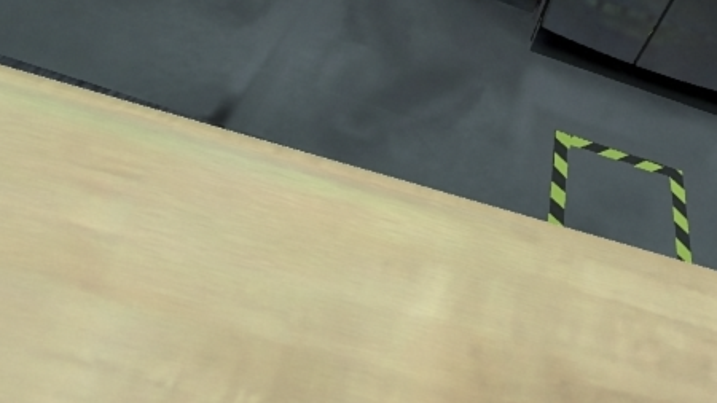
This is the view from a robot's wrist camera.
How much depth separates pixel (118,357) from pixel (204,45)?
1666 mm

closer to camera: pixel (540,262) or pixel (611,177)?
pixel (540,262)

the depth at pixel (238,324)?
195 mm

Along the viewing direction, how far away is pixel (394,300)?
204 mm

What is the distance between the camera and pixel (171,281)?
205 mm

Roughly how far is pixel (171,281) from pixel (118,357) in the actual scene?
33 mm

